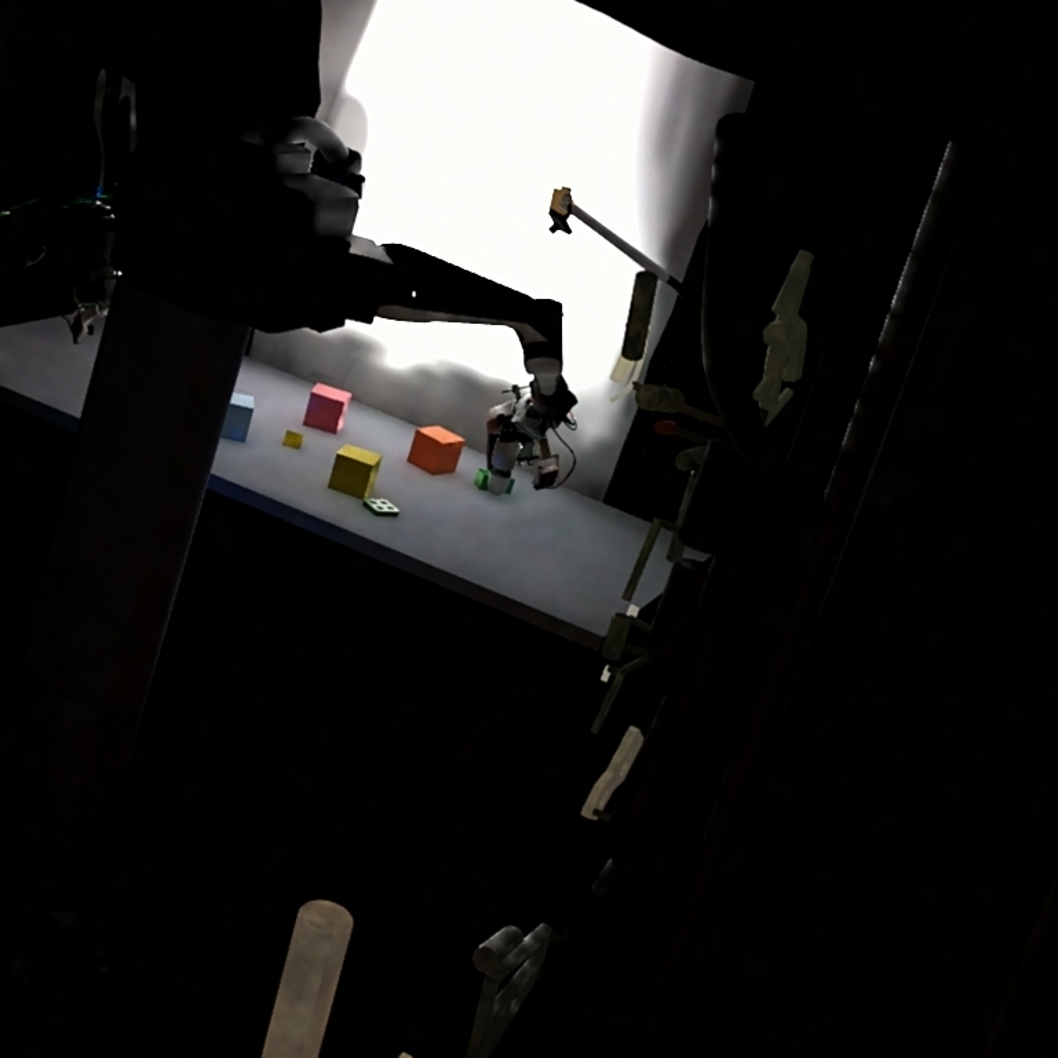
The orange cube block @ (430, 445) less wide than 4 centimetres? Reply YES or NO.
NO
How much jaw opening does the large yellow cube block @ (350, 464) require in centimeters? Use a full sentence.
The large yellow cube block @ (350, 464) has a width of 7 centimetres.
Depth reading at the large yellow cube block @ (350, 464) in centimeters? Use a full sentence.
In camera coordinates, the large yellow cube block @ (350, 464) has a depth of 326 centimetres.
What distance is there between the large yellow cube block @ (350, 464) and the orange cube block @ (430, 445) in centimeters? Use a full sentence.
The large yellow cube block @ (350, 464) and the orange cube block @ (430, 445) sit about 25 centimetres from each other.
